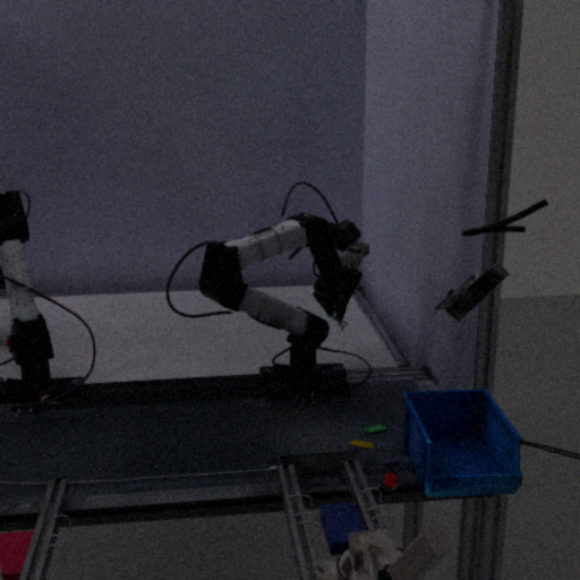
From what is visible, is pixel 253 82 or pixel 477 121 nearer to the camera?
pixel 477 121

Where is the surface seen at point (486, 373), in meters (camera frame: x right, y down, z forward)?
(0.408, 0.173, 1.663)

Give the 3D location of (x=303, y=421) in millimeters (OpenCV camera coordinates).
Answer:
(27, 277, 1680)

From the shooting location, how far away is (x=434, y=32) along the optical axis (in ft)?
5.90

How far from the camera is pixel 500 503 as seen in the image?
1479 millimetres

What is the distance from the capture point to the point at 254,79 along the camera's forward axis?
2445 mm

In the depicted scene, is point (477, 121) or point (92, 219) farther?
point (92, 219)

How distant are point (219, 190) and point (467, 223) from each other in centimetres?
108.0

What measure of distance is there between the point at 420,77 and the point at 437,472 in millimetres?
954

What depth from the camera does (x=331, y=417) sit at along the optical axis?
1.70m

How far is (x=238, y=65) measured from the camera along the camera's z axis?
95.52 inches

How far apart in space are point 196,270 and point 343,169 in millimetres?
576

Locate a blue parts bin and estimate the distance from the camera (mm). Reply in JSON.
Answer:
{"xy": [440, 434], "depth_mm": 1587}

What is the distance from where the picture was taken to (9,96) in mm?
2377

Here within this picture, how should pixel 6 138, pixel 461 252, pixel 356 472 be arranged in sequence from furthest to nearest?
1. pixel 6 138
2. pixel 461 252
3. pixel 356 472

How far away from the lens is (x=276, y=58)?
2.43m

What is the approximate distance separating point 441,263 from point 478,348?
0.27m

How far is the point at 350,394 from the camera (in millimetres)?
1807
